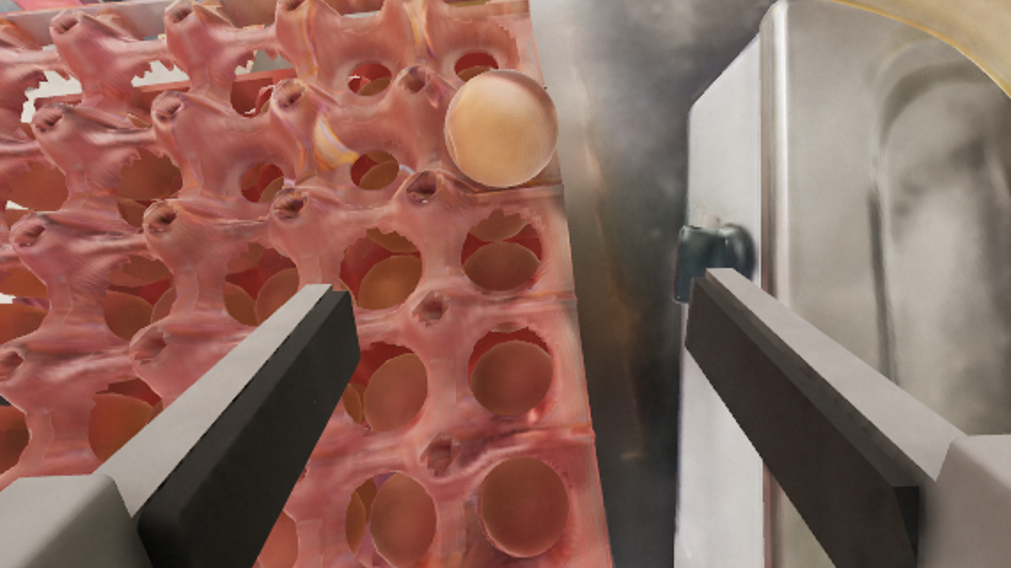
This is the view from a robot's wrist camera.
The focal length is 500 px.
**Could a parallel gripper set to 0.03 m close around the brown egg located at (x=493, y=137)? (yes/no)**
No

**Give an estimate of the distance between the brown egg located at (x=493, y=137) and the red egg tray located at (x=559, y=430). Answer in metres. Roughly is fine.**
A straight line from the brown egg located at (x=493, y=137) to the red egg tray located at (x=559, y=430) would be 0.10 m long.

